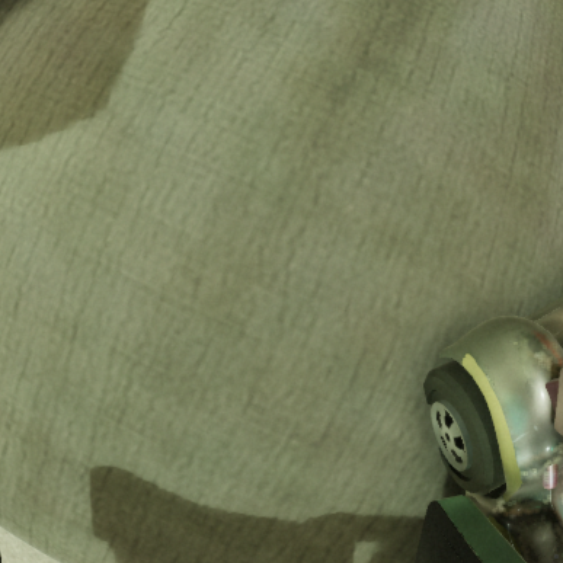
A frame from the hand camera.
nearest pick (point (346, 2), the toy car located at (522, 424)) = the toy car located at (522, 424)
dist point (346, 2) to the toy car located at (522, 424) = 10.4 centimetres
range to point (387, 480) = 8.7 centimetres
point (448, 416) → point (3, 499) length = 10.6 centimetres
